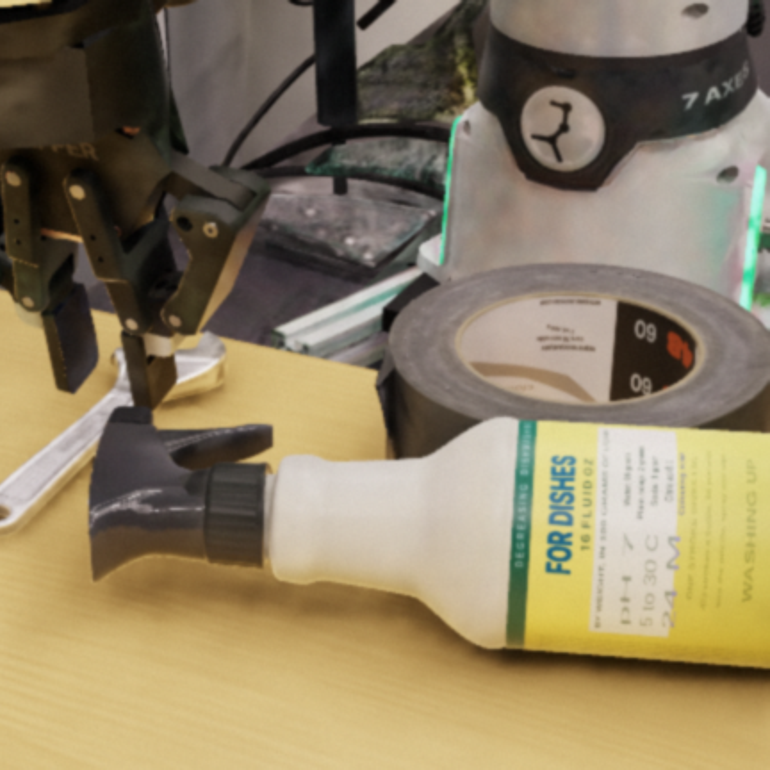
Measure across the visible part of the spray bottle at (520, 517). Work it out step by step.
Actual size: about 6.7 cm
Edge pixels: (512, 648), (526, 420)
Size in pixels = sqrt((526 - 512)^2 + (648 - 420)^2) = 228 px
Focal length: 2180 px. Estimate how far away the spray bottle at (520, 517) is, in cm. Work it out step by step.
Depth = focal length * actual size / size in pixels = 2180 * 6.7 / 228 = 64.1 cm
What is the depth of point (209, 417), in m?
0.80
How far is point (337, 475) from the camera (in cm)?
65.4
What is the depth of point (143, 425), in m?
0.71
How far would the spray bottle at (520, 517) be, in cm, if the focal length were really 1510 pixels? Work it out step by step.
Depth = focal length * actual size / size in pixels = 1510 * 6.7 / 228 = 44.4 cm
